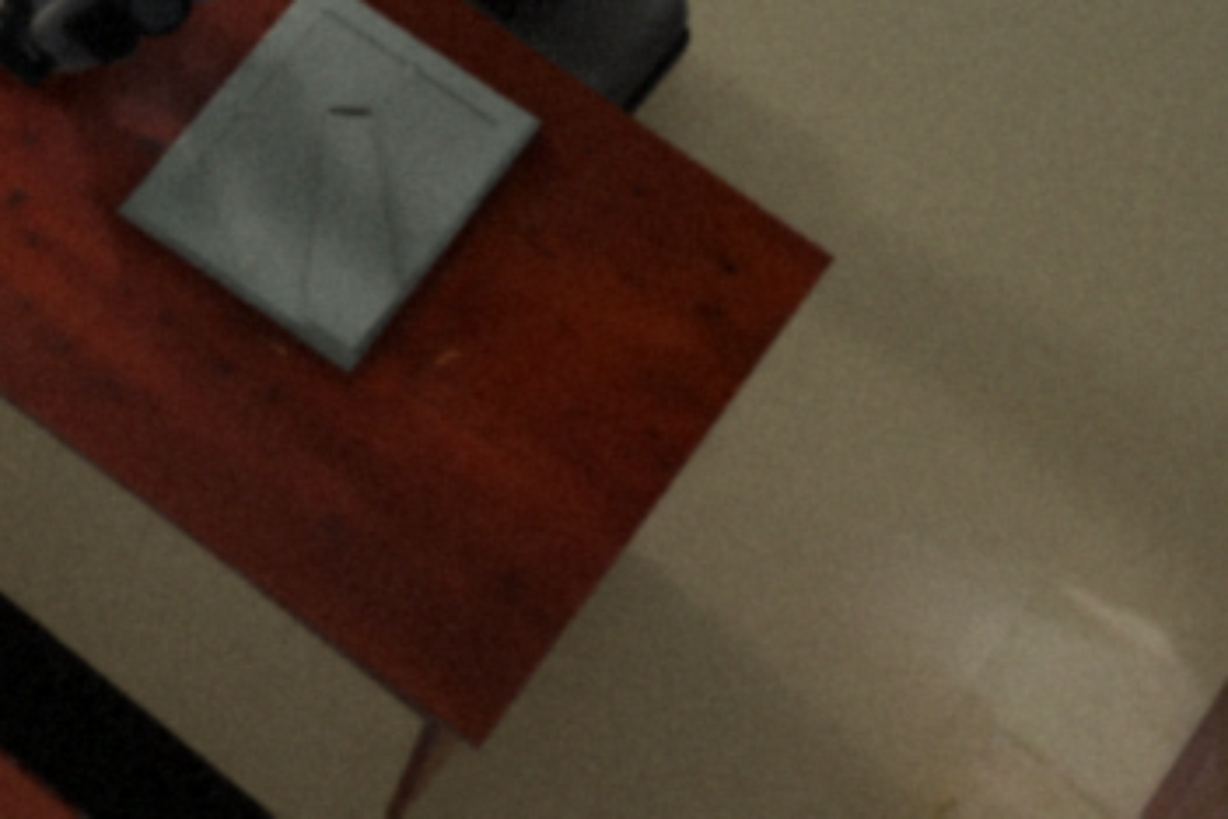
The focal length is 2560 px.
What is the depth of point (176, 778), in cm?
286.0
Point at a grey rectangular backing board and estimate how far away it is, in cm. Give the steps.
Pixel: (393, 152)
Endpoints: (253, 98), (412, 232)
Apparent size = sqrt((412 - 253)**2 + (232 - 98)**2) = 208 px
Real size ~ 20.0 cm
Distance from the camera = focal length * real size / apparent size = 2560 * 20.0 / 208 = 246.2 cm
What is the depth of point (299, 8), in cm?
246.4
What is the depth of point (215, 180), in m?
2.385
